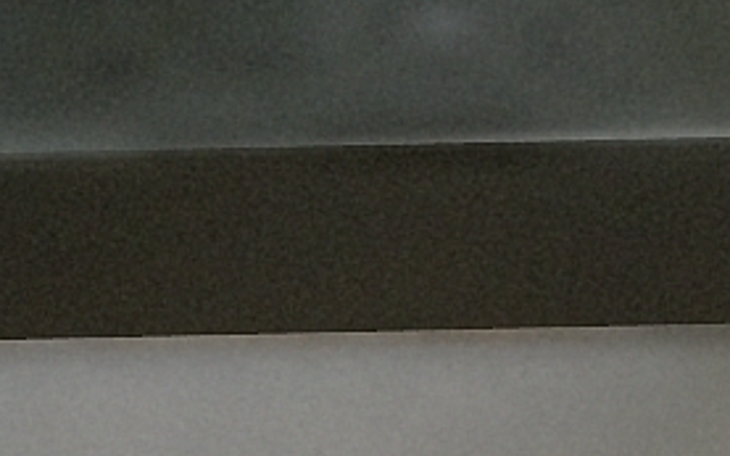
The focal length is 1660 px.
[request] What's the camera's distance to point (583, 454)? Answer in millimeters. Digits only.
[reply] 154
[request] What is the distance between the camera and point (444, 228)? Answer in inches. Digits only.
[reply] 4.9
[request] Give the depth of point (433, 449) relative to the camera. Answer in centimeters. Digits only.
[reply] 15.3
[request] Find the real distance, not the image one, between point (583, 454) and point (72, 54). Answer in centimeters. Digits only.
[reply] 6.1
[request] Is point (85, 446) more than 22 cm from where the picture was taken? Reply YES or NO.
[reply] NO
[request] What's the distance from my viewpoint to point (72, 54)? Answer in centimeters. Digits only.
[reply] 12.5
